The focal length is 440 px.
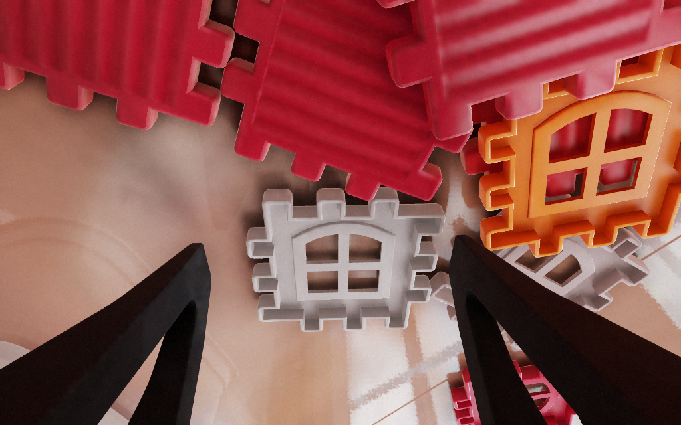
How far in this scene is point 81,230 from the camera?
12.3 cm

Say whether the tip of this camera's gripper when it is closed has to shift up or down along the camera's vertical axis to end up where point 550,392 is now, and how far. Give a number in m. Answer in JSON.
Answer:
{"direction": "down", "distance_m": 0.062}

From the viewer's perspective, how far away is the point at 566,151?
105 mm

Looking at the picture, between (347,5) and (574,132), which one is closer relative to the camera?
(347,5)

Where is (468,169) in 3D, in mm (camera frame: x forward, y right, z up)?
(108, 32, 11)

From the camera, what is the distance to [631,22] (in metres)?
0.077

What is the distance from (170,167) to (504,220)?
3.44 inches

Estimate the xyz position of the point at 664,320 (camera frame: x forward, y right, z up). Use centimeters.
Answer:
(15.8, 11.8, -3.9)

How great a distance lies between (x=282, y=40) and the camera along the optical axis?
0.086 m

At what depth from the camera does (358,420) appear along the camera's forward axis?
0.193m

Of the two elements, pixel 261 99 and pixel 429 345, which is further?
pixel 429 345

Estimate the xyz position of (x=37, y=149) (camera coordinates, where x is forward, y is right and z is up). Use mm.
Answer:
(107, -74, 15)

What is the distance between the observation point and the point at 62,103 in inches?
3.67

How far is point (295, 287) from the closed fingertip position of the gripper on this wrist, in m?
0.023

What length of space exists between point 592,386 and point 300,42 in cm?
7.6

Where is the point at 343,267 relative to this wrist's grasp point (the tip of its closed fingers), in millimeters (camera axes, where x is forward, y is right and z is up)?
(12, 4, -5)

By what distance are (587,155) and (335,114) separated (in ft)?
0.200

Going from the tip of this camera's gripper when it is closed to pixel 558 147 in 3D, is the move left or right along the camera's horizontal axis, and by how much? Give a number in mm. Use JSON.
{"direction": "right", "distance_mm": 55}

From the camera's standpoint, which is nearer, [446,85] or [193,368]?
[446,85]

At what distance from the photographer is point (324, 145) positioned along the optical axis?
99mm

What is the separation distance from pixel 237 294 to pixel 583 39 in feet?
0.377

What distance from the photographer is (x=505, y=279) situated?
8.7 cm

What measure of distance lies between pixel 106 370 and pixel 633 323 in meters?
0.170

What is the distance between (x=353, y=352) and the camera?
0.533ft

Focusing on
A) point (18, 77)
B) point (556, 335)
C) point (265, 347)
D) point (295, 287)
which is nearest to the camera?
point (556, 335)

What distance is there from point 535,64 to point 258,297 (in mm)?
104

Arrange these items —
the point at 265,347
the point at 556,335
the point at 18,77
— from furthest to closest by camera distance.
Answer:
the point at 265,347, the point at 18,77, the point at 556,335
